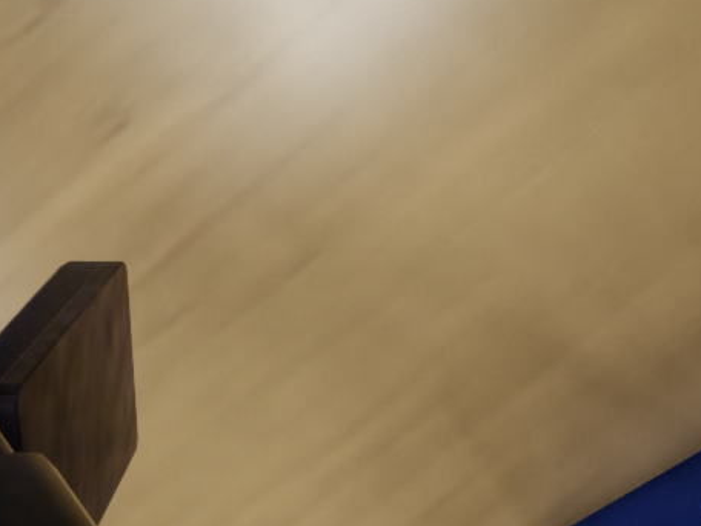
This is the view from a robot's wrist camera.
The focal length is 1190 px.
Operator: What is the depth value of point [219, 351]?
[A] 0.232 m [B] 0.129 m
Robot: A
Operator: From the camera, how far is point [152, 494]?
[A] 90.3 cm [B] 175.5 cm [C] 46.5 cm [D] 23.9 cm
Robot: D
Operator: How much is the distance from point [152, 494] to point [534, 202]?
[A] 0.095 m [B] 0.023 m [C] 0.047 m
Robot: A
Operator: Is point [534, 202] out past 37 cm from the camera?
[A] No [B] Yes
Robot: A
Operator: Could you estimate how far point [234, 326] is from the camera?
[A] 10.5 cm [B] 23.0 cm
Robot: B
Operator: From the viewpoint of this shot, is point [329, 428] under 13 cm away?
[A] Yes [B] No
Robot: B
